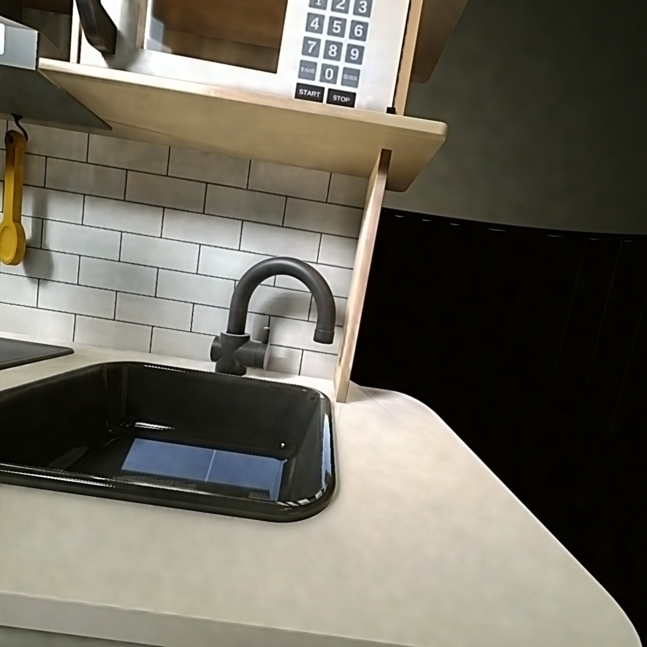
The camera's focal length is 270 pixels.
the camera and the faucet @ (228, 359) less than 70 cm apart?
Yes
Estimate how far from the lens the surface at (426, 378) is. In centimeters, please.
114.5 cm
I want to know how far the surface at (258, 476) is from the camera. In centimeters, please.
24.2 cm
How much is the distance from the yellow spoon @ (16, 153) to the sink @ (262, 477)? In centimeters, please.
44.4 cm
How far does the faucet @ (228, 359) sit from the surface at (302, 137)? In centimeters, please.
24.2 cm
